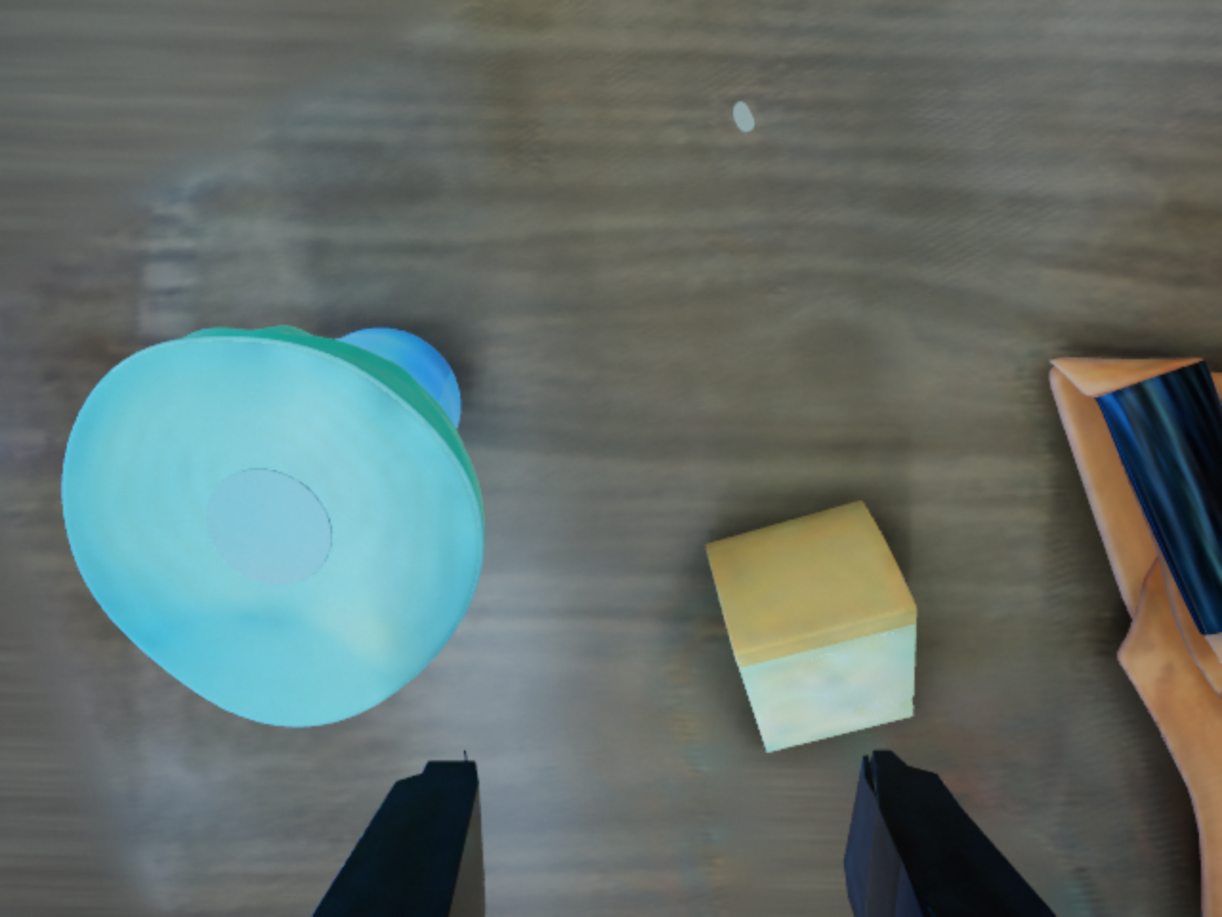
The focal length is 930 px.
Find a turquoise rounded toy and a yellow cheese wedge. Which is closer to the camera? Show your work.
Turquoise rounded toy: pixel (239, 570), depth ≈ 13.3 cm
Yellow cheese wedge: pixel (844, 675), depth ≈ 20.0 cm
Compare the depths: 13.3 < 20.0
Closer to the camera: turquoise rounded toy
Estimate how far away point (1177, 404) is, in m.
0.188
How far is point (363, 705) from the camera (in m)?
0.140
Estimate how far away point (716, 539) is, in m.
0.214
